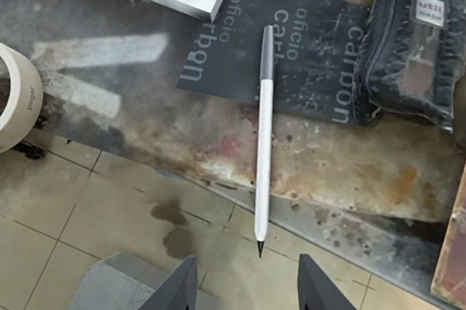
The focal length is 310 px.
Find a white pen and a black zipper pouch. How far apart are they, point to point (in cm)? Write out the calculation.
White pen: at (265, 152), depth: about 23.7 cm
Black zipper pouch: at (422, 49), depth: about 22.7 cm
Gap across the image: about 14.0 cm
Depth gap = 23.7 - 22.7 = 1.0 cm
Total distance = sqrt(gap across the image^2 + depth gap^2) = sqrt(14.0^2 + 1.0^2) = 14.0 cm
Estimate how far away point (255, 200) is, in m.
0.24
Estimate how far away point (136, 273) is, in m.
1.11
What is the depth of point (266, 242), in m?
1.30
